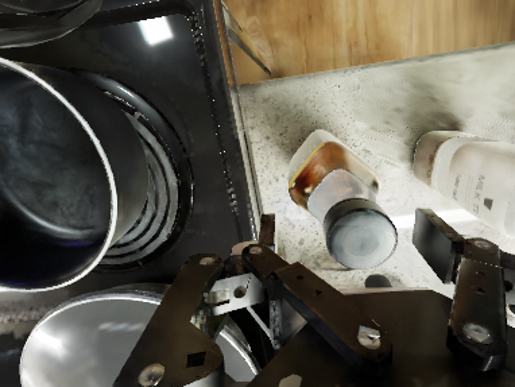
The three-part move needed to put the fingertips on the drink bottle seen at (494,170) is 12.3 cm right, 1.4 cm up and 6.0 cm forward.
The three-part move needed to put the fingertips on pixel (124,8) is 17.5 cm left, 13.8 cm up and 14.9 cm forward.
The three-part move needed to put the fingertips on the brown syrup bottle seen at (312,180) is 1.2 cm left, 0.6 cm up and 6.4 cm forward.
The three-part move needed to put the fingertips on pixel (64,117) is 24.8 cm left, 4.5 cm up and 14.4 cm forward.
